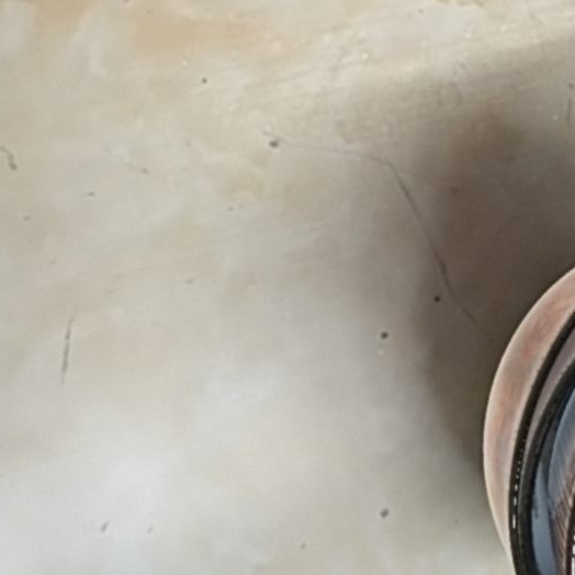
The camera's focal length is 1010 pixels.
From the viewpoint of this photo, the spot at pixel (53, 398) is 246 mm away.
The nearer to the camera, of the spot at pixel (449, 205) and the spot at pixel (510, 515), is the spot at pixel (510, 515).
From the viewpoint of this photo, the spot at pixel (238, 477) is 265 mm away.
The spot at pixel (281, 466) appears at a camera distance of 268 mm.
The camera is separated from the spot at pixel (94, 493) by 254 mm.
